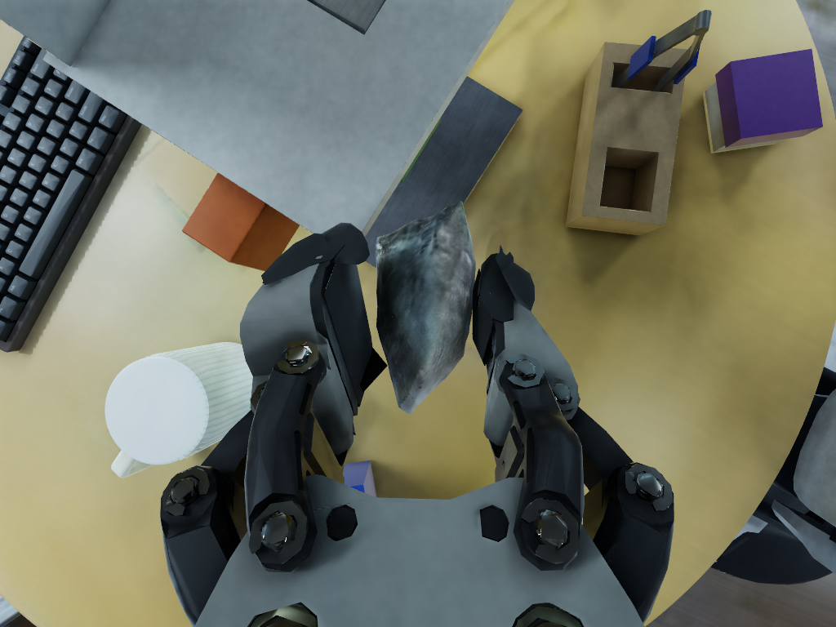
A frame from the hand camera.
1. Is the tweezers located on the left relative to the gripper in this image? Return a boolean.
False
